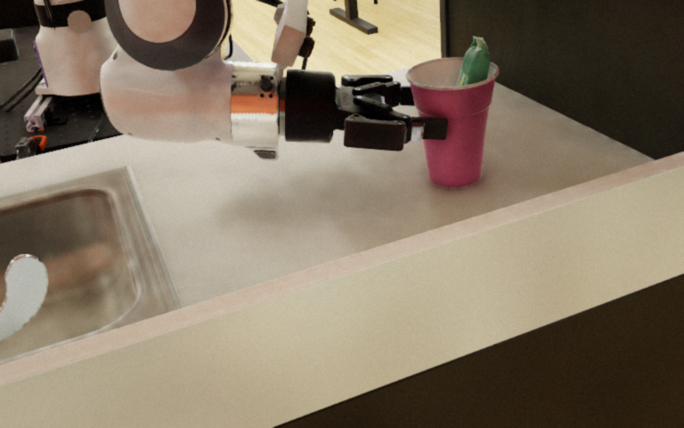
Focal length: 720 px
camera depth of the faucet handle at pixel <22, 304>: 52.4 centimetres.
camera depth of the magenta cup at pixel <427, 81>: 77.4 centimetres.
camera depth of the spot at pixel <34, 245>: 86.7 centimetres.
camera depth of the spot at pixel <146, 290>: 65.6 centimetres.
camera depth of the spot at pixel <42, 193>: 86.1 centimetres.
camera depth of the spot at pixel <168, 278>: 66.8 centimetres.
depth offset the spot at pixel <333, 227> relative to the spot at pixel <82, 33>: -37.6 centimetres.
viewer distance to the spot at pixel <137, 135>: 73.1 centimetres.
